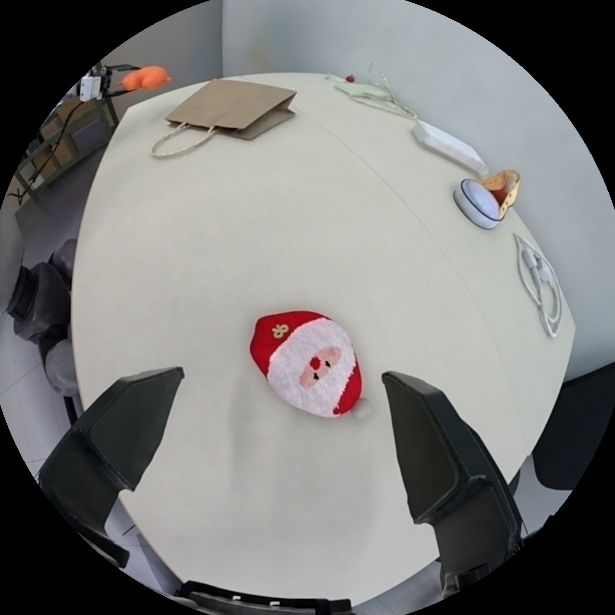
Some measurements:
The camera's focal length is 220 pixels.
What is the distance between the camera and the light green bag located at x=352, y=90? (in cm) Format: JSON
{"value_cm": 40.4}
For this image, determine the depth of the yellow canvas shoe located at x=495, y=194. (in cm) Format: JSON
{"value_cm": 27.5}
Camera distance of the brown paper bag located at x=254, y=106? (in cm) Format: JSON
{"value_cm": 24.2}
